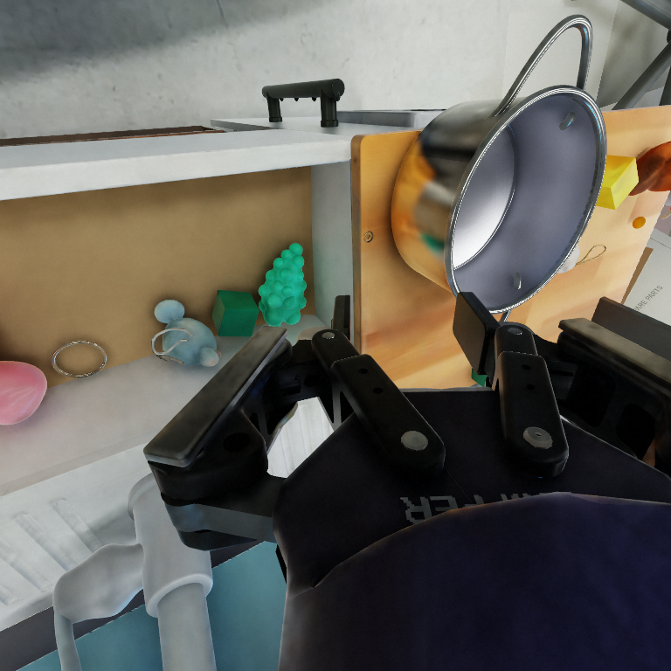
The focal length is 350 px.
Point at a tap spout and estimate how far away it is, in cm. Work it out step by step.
Position in the image: (186, 650)
Edge pixels: (159, 631), (209, 626)
Size in pixels = sqrt((209 - 159)^2 + (631 - 626)^2) = 50 px
Physical size ≈ 2.5 cm
Depth = focal length * physical size / size in pixels = 350 * 2.5 / 50 = 17.5 cm
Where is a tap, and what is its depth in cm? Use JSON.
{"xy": [67, 653], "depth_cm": 17.6}
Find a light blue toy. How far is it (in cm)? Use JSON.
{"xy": [197, 337], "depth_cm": 28.4}
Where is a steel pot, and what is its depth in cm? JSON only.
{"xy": [481, 206], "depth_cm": 26.6}
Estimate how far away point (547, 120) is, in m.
0.216
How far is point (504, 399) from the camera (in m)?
0.086
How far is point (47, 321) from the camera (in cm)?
25.4
